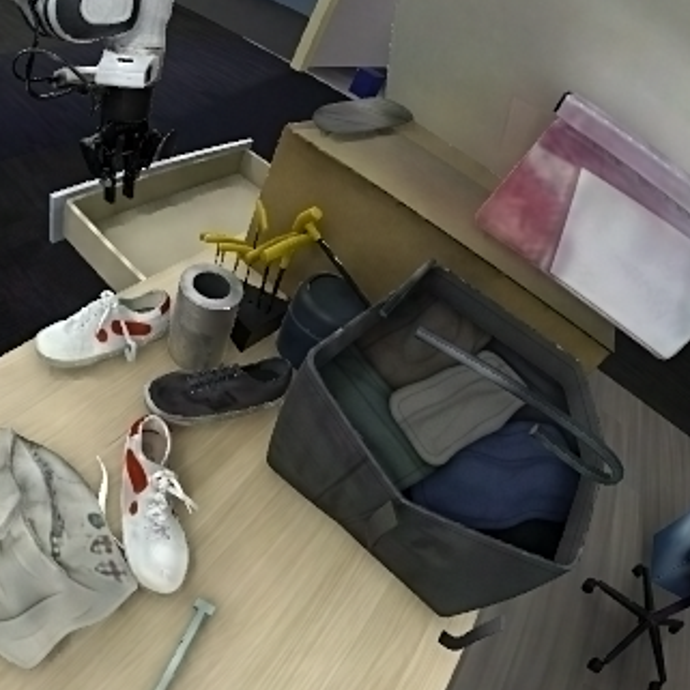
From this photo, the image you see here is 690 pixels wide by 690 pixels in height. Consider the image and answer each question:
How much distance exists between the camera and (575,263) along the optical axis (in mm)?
725

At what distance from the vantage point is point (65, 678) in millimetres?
408

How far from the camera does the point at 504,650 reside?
4.827 feet

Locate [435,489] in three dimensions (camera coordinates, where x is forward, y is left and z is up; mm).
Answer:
(497, -93, -156)

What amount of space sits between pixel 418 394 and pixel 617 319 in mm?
420

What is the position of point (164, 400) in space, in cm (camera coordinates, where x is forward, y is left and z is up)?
(68.4, 26.7, -8.8)

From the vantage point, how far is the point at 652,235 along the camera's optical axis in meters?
0.631

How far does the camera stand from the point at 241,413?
754mm

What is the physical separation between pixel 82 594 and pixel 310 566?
0.309 meters

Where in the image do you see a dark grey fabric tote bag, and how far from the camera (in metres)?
[394,403], 0.552 metres

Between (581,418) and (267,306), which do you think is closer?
(581,418)

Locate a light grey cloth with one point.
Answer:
(13, 564)

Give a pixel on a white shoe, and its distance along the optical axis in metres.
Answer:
[149, 501], 0.548 metres

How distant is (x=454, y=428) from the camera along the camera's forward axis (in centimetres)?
56.2

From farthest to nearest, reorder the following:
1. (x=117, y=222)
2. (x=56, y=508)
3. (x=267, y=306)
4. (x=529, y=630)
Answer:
(x=529, y=630), (x=117, y=222), (x=267, y=306), (x=56, y=508)

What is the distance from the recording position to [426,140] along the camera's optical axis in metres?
1.043

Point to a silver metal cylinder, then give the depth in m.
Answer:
(207,282), 0.744 m

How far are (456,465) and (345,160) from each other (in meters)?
0.530

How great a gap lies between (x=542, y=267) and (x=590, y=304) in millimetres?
107

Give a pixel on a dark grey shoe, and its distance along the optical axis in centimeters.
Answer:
(205, 387), 71.0 centimeters

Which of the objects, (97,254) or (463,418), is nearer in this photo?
(463,418)

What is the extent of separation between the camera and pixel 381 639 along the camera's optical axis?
592mm
